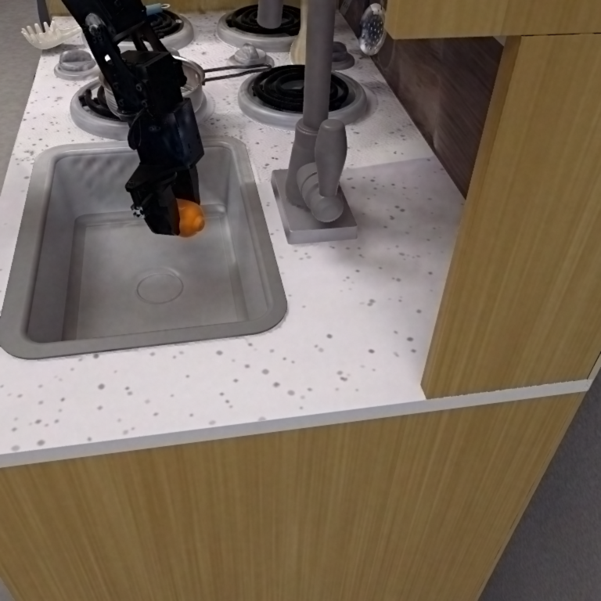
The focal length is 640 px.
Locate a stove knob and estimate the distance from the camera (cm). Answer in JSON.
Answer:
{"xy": [80, 62], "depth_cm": 69.6}

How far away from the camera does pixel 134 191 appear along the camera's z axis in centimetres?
48.3

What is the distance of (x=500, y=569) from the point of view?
74.6 cm

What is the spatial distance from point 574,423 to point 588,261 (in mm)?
289

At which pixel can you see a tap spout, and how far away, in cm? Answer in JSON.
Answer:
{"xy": [321, 41], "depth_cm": 42.4}

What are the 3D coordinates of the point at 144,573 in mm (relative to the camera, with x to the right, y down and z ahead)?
(-112, 196, 457)

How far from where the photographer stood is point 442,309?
339mm

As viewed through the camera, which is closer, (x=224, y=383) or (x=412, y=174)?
(x=224, y=383)

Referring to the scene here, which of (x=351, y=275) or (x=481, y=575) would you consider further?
(x=481, y=575)

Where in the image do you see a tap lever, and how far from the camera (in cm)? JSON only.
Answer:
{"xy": [325, 149], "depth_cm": 42.1}

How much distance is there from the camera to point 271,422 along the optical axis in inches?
14.37

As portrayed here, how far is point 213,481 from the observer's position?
1.295 feet

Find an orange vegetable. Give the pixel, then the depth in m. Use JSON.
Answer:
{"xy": [189, 215], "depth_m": 0.537}

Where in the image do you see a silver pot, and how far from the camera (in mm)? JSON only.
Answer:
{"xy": [192, 66], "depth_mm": 617}

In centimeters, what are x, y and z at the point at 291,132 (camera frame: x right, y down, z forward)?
(-0.9, -16.3, 61.9)

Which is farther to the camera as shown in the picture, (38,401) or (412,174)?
(412,174)

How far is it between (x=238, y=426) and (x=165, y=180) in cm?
22.8

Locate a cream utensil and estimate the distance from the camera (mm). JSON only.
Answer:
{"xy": [50, 37], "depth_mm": 730}

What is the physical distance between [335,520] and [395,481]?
5.7 centimetres

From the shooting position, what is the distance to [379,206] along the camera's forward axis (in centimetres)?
53.0

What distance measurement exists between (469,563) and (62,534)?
0.34m

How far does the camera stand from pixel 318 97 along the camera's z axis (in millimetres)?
451

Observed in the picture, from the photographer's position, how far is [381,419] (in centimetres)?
38.3
